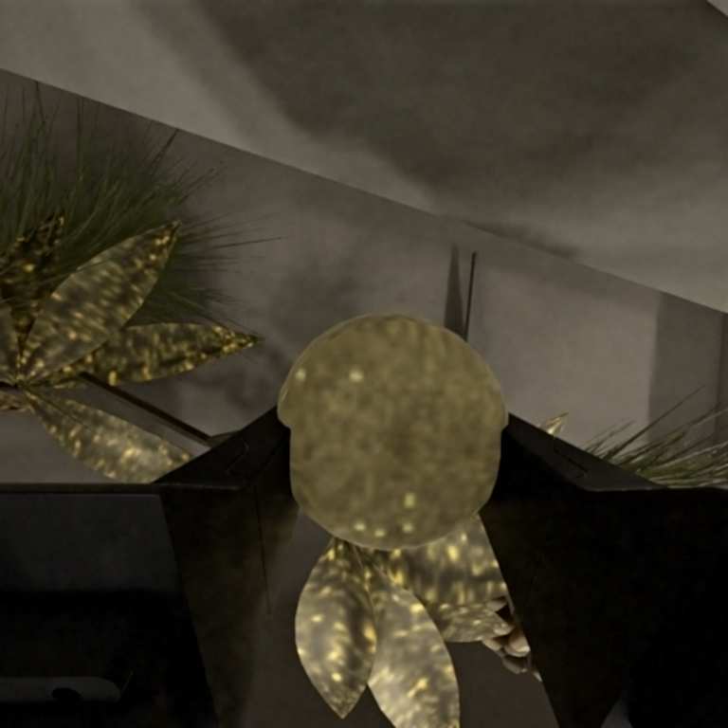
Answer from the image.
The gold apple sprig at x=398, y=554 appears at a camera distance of 98 millimetres.
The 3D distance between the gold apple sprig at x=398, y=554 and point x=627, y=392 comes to 282 millimetres.
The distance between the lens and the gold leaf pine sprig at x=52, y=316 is 123 millimetres.
